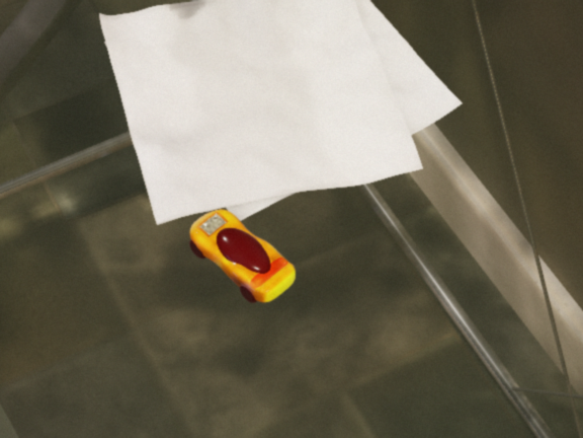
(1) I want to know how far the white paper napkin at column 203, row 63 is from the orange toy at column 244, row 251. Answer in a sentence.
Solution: The white paper napkin at column 203, row 63 and the orange toy at column 244, row 251 are 0.15 m apart.
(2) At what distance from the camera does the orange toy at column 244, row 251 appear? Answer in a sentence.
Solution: Relative to the camera, the orange toy at column 244, row 251 sits at a depth of 1.15 m.
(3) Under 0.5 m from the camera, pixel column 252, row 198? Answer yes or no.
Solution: no
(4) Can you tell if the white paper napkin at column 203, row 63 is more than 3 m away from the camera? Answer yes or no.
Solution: no
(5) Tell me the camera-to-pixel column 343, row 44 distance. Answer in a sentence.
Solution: The distance from the camera to pixel column 343, row 44 is 1.27 m.
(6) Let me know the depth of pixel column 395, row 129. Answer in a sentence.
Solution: Pixel column 395, row 129 has a depth from the camera of 1.22 m.
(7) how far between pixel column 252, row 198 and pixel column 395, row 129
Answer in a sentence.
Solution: Between pixel column 252, row 198 and pixel column 395, row 129, the distance is 0.10 m.
